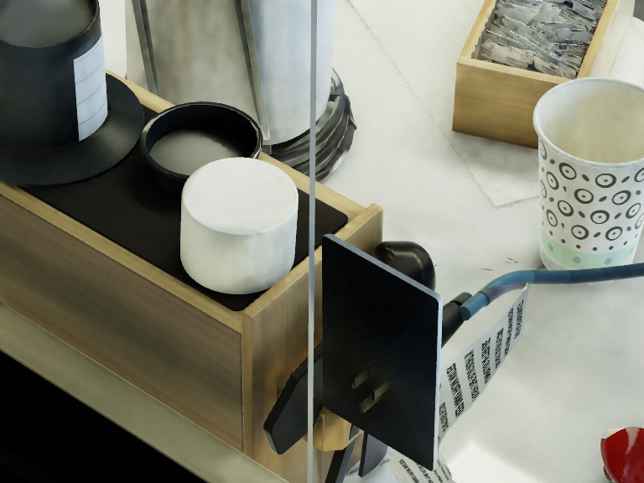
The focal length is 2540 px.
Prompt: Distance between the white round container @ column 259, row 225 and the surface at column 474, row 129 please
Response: Approximately 1.5 ft

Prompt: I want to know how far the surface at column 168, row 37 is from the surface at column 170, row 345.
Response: Approximately 1.0 ft

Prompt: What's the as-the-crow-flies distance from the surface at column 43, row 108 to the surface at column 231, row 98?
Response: Approximately 0.9 ft

